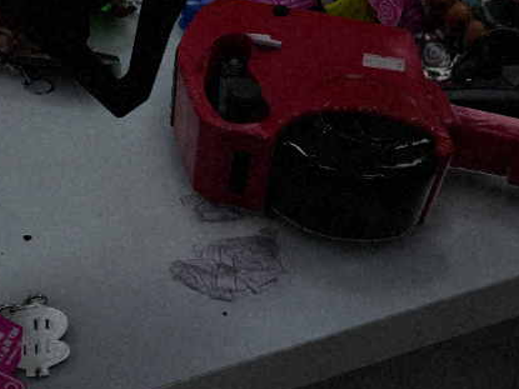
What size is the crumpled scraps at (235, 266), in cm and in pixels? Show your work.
Physical size ≈ 5.3 cm
Edge pixels: (178, 281), (279, 256)
Apparent size = √((279 - 178)² + (281 - 256)²) = 104 px
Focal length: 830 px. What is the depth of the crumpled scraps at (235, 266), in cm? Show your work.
Distance = focal length · physical size / apparent size = 830 · 5.3 / 104 = 42.3 cm
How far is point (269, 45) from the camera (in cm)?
43.9
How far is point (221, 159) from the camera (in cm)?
40.5
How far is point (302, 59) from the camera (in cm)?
43.5
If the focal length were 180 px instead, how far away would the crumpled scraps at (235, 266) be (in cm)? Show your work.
Distance = focal length · physical size / apparent size = 180 · 5.3 / 104 = 9.2 cm
